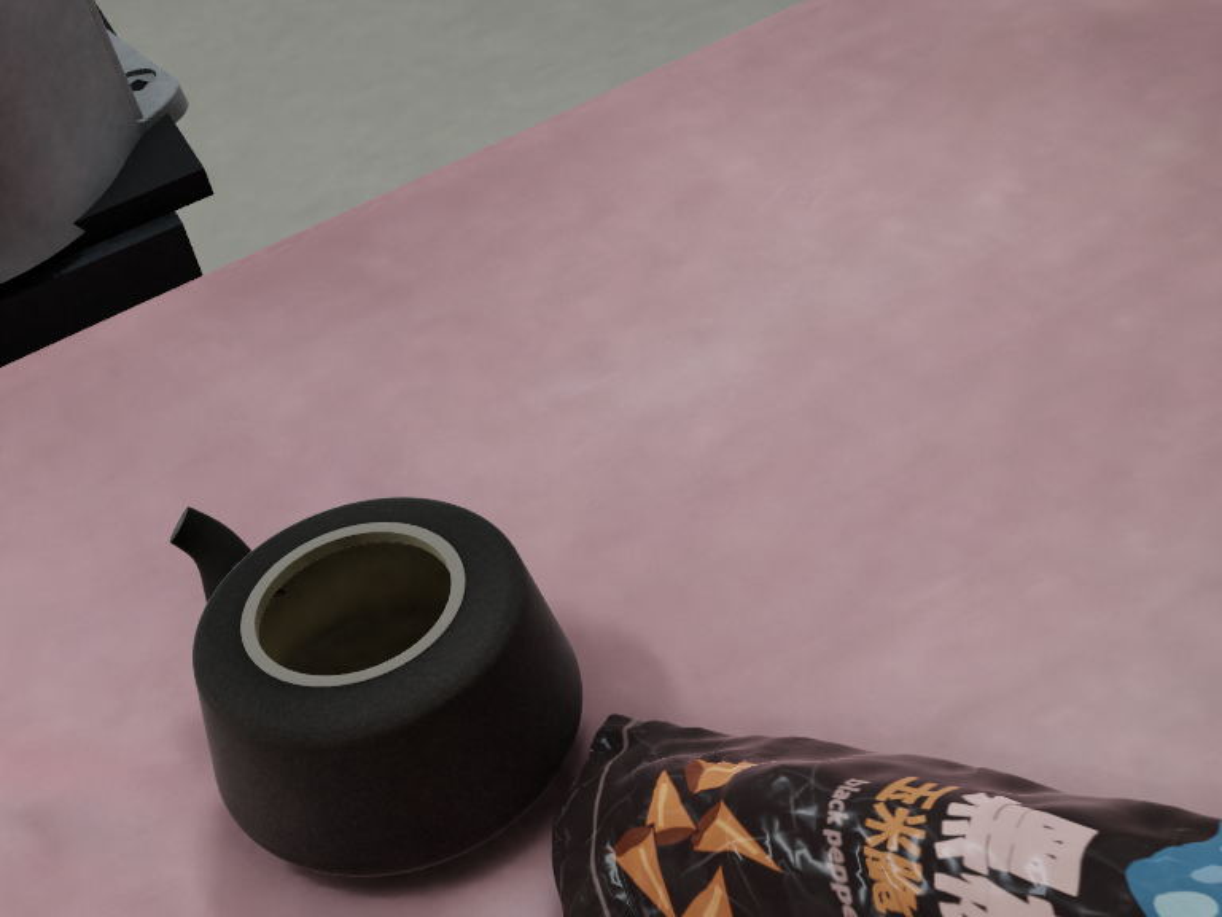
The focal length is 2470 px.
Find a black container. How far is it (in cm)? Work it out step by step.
Position in the image: (374, 742)
Opposite edges: (200, 706), (569, 642)
Span in the image = √((569 - 200)² + (706 - 642)²) = 375 px
True span ≈ 9.4 cm
Distance from the camera = focal length · true span / span in the image = 2470 · 9.4 / 375 = 61.9 cm
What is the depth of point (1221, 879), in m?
0.534
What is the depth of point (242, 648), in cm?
61.2
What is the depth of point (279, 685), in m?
0.600
